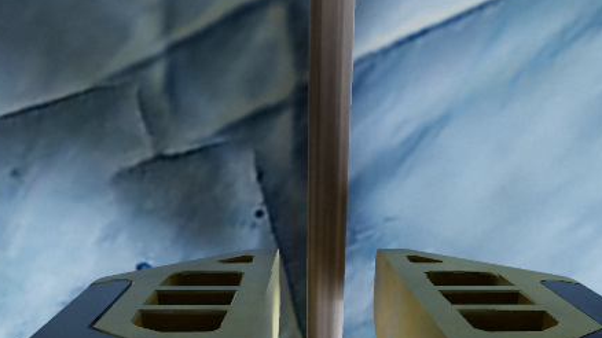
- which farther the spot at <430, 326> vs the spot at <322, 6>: the spot at <322, 6>
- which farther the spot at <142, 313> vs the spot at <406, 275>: the spot at <406, 275>
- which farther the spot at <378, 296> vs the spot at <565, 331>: the spot at <378, 296>
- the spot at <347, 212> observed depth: 15.7 cm
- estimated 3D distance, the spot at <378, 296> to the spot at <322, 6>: 5.1 cm
